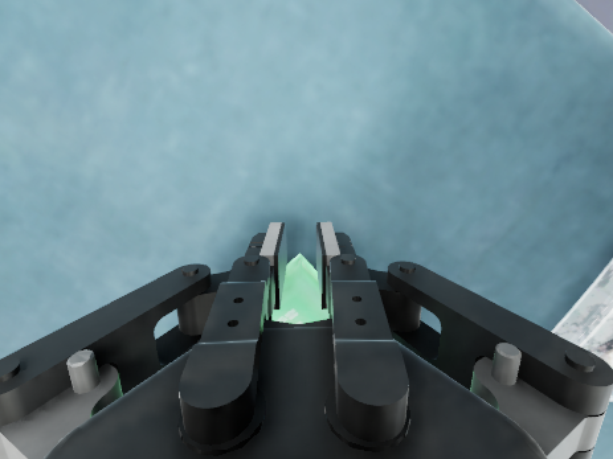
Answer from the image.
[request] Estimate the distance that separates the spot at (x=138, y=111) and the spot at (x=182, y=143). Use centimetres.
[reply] roughly 2.3 cm
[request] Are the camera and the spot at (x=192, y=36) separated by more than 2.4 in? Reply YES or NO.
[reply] YES
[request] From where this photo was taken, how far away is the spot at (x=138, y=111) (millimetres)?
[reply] Estimated at 156 mm.
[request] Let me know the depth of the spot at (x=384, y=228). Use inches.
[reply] 7.0 in or so.
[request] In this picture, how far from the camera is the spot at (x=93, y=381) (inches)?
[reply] Its depth is about 3.1 in.
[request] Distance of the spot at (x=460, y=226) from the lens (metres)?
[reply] It's about 0.177 m away.
